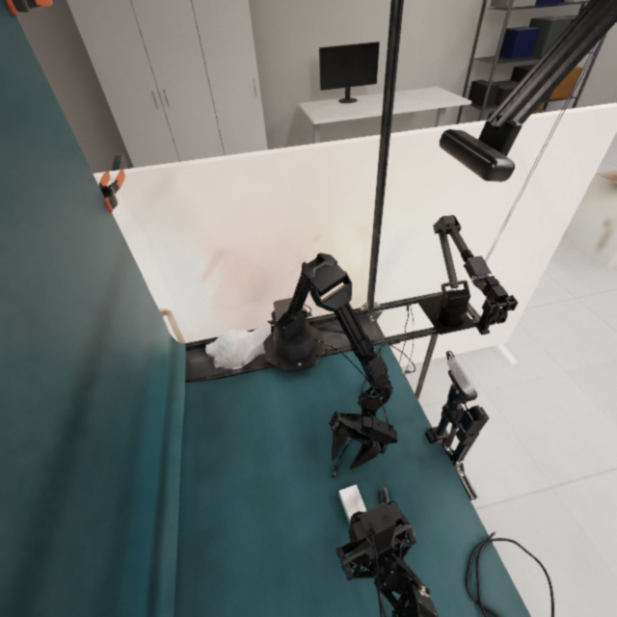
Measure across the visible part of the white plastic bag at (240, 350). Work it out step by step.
True size ≈ 12.1 cm
Opposite edges: (237, 330), (243, 366)
Size in the image = √((243 - 237)² + (366 - 330)²) = 36 px
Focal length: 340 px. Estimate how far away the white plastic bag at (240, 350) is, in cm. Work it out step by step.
Depth = focal length × true size / size in the image = 340 × 12.1 / 36 = 114.3 cm
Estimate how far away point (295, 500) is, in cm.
85.2
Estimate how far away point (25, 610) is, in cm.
39.0
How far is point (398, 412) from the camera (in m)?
1.008
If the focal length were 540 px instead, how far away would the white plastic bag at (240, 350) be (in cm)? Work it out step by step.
Depth = focal length × true size / size in the image = 540 × 12.1 / 36 = 181.5 cm
